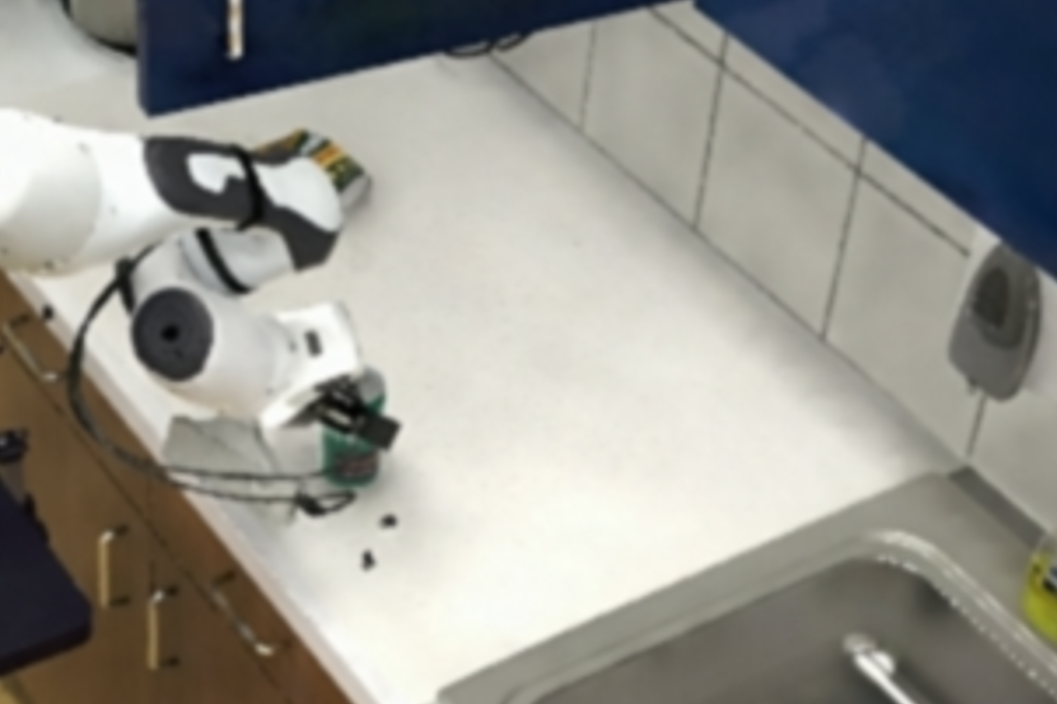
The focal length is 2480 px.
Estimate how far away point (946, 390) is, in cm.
227.0
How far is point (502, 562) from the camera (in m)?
2.16
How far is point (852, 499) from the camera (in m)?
2.23
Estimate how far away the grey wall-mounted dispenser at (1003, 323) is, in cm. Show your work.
Actual size ≈ 7.2 cm
Edges: (959, 309), (1039, 336)
Size in the image = sqrt((1039 - 959)^2 + (336 - 309)^2) = 84 px
Distance from the camera = focal length * actual size / size in the image = 2480 * 7.2 / 84 = 212.6 cm
